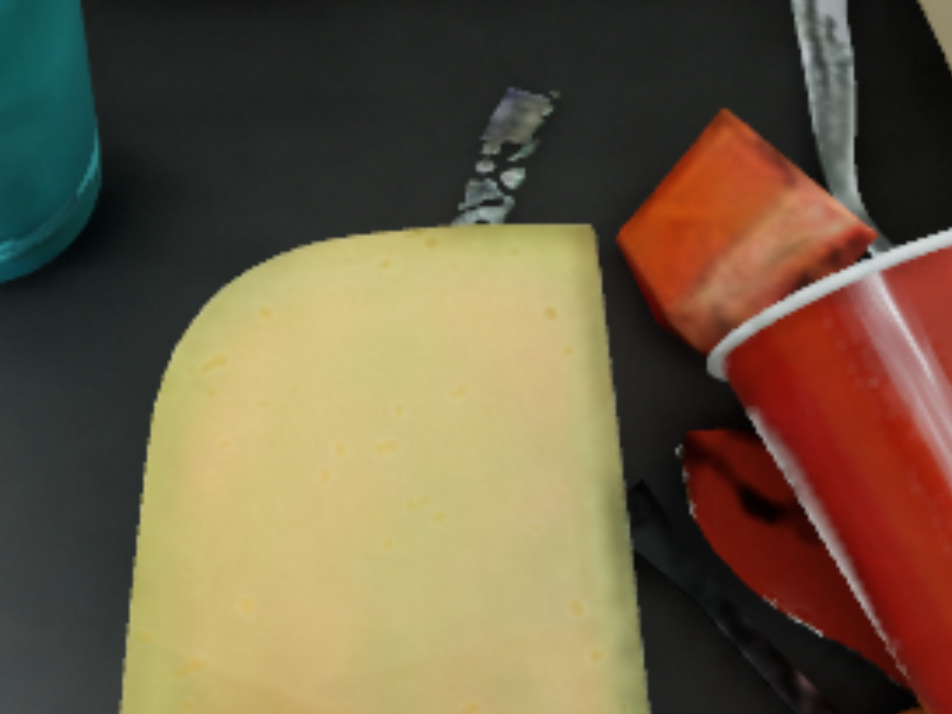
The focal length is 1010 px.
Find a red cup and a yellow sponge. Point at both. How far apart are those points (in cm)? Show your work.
Red cup: pixel (922, 369), depth ≈ 18.2 cm
Yellow sponge: pixel (474, 698), depth ≈ 14.4 cm
Difference across the image ≈ 9.7 cm
Depth difference = 18.2 − 14.4 = 3.8 cm
Straight-line distance = √(difference across the image² + depth difference²) = √(9.7² + 3.8²) = 10.4 cm
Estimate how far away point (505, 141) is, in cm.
27.7
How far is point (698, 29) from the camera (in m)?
0.29
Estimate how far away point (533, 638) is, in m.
0.15
